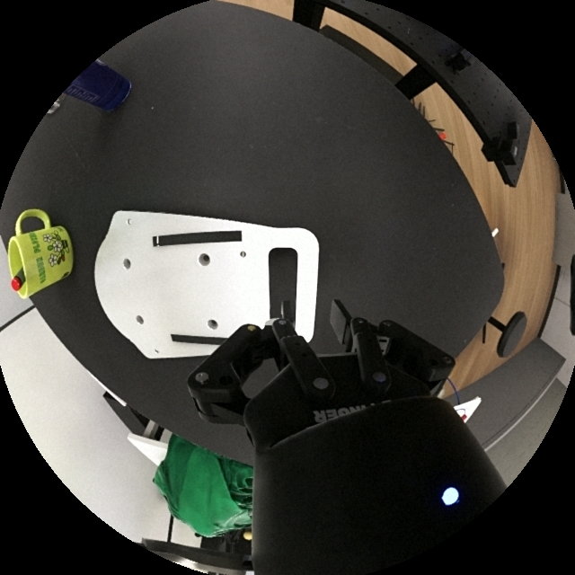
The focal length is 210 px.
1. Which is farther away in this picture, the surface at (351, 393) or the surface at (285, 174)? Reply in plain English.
The more distant is the surface at (285, 174).
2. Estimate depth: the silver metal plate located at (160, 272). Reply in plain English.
About 0.185 m.
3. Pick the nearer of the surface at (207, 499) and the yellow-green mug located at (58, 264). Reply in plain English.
The yellow-green mug located at (58, 264), I think.
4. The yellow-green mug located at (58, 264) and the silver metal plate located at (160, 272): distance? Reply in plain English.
My estimate is 0.191 m.
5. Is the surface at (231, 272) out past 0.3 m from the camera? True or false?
false
